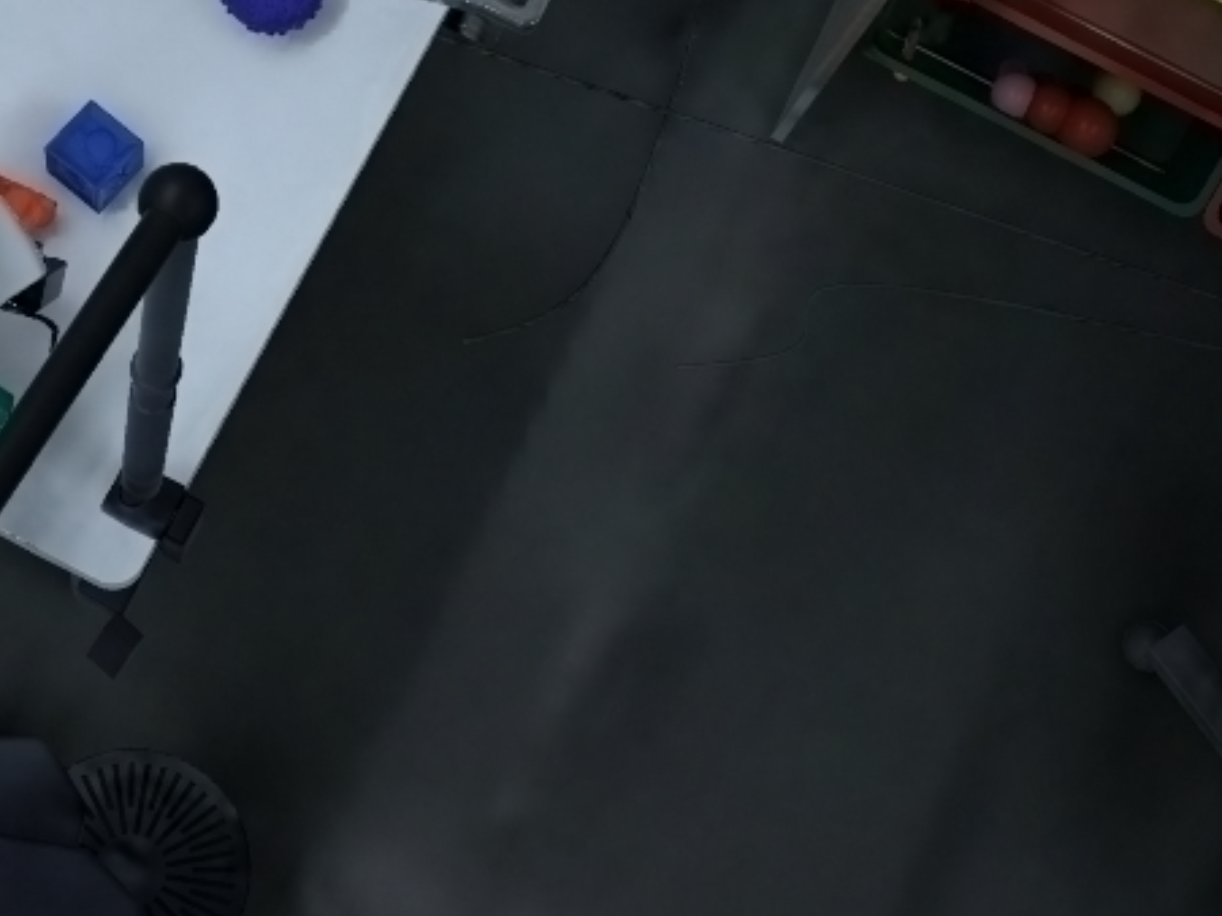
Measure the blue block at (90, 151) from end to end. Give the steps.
Physical span ~ 6.8 cm
Edges: (65, 126), (125, 186)
Apparent span = sqrt((125 - 65)**2 + (186 - 126)**2) = 85 px
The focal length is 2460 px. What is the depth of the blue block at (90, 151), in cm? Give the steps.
Distance from the camera = focal length * physical span / apparent span = 2460 * 6.8 / 85 = 196.8 cm
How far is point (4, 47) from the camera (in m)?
1.922
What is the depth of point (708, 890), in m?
2.503
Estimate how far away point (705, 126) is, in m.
2.785
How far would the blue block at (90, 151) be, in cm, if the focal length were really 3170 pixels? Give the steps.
Distance from the camera = focal length * physical span / apparent span = 3170 * 6.8 / 85 = 253.6 cm
